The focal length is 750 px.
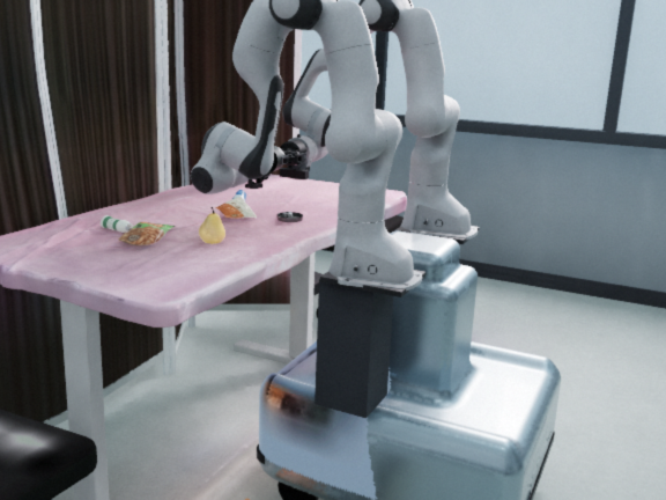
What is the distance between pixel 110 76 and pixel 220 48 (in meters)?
0.781

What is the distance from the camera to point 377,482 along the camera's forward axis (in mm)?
1873

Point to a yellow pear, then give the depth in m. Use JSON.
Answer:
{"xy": [212, 232], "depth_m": 2.006}

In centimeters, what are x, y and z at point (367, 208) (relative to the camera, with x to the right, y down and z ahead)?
(7.8, -9.4, 171.4)

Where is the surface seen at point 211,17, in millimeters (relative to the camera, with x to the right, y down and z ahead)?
(-496, -943, 3013)

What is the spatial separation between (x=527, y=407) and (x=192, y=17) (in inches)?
79.59

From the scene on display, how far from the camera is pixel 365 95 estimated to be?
1.644m

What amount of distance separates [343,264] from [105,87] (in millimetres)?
1111

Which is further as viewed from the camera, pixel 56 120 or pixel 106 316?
pixel 106 316

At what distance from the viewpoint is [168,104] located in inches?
101.86

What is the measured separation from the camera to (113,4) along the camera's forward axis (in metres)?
2.321

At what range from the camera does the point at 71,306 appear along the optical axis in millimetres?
1744

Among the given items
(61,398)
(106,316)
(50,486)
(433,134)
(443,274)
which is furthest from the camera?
(106,316)

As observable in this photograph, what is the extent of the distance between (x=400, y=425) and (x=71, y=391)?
0.817m

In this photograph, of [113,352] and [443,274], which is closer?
[443,274]

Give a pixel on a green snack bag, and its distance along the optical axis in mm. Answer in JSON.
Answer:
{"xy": [135, 236], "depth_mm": 1983}

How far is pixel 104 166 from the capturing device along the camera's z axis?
2.386m

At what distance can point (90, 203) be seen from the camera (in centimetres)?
234.6

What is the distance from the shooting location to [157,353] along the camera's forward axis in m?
2.798
